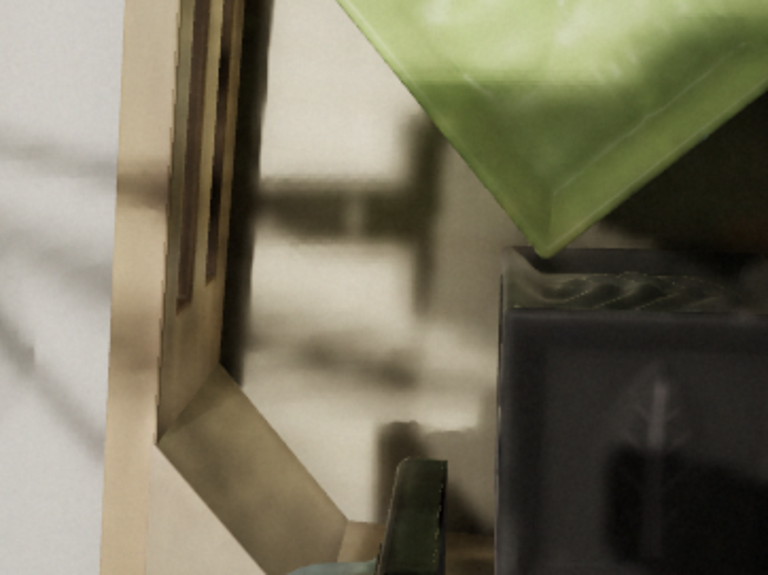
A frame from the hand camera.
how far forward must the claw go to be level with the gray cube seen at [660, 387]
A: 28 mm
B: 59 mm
A

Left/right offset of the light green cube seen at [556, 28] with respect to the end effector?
Left 16 mm.

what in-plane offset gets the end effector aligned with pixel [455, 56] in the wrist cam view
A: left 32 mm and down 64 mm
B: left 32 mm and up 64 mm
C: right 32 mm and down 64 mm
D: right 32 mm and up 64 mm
B

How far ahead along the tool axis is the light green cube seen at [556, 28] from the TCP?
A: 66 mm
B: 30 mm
B

